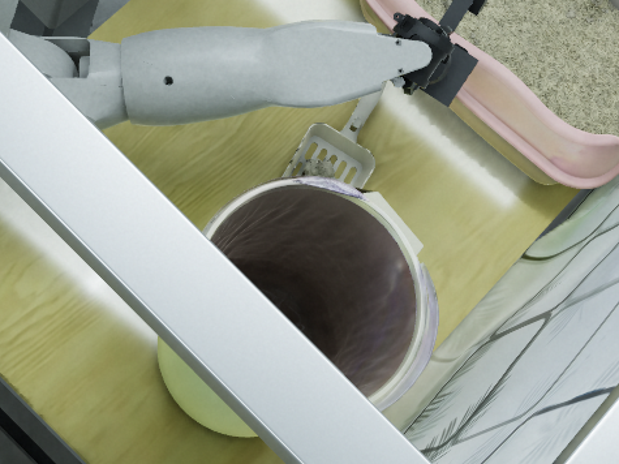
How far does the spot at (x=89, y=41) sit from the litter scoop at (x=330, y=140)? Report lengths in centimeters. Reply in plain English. About 43 centimetres, straight-line.
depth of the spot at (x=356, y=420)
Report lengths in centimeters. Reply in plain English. 93 centimetres from the camera.
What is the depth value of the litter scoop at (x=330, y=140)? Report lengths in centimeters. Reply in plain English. The litter scoop at (x=330, y=140) sits about 187 centimetres away.
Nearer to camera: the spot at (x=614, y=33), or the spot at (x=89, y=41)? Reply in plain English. The spot at (x=89, y=41) is nearer the lens.
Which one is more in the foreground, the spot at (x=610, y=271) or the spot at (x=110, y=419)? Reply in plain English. Should be the spot at (x=610, y=271).
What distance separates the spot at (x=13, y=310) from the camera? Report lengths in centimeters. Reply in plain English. Roughly 171 centimetres.
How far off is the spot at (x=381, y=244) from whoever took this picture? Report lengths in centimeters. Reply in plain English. I'd say 156 centimetres.
